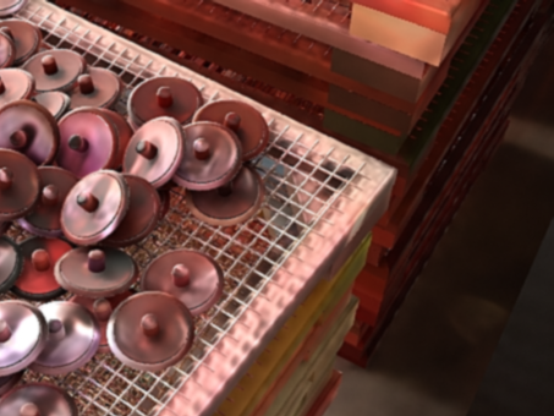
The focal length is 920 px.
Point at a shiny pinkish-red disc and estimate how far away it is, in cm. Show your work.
Location: (109, 196)
Endpoints: (66, 236), (124, 177)
Apparent span = sqrt((124 - 66)^2 + (236 - 177)^2) = 83 px
Physical span: about 7.1 cm
Distance from the camera = focal length * physical span / apparent span = 920 * 7.1 / 83 = 78.7 cm
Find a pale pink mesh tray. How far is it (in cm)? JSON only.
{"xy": [322, 190], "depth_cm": 83.8}
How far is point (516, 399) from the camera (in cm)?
116.3
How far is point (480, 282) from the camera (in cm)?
161.8
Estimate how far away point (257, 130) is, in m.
0.830
